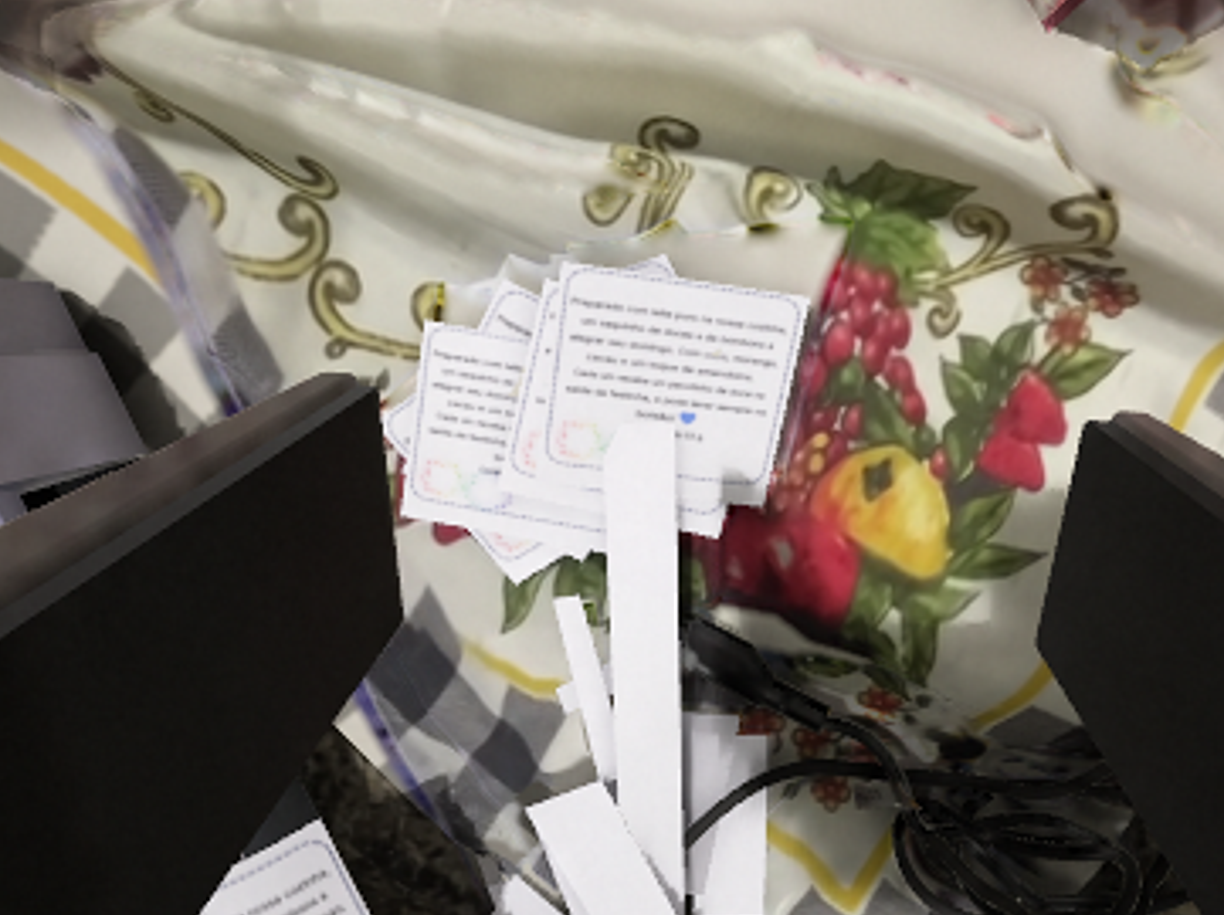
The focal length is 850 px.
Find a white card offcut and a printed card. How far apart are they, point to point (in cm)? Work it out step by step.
White card offcut: at (588, 679), depth: about 24.9 cm
Printed card: at (608, 327), depth: about 21.8 cm
Offset across the image: about 9.7 cm
Depth offset = 24.9 - 21.8 = 3.1 cm
Distance = sqrt(offset across the image^2 + depth offset^2) = sqrt(9.7^2 + 3.1^2) = 10.2 cm
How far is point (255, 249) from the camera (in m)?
0.225
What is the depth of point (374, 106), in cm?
20.9
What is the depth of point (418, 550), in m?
0.241
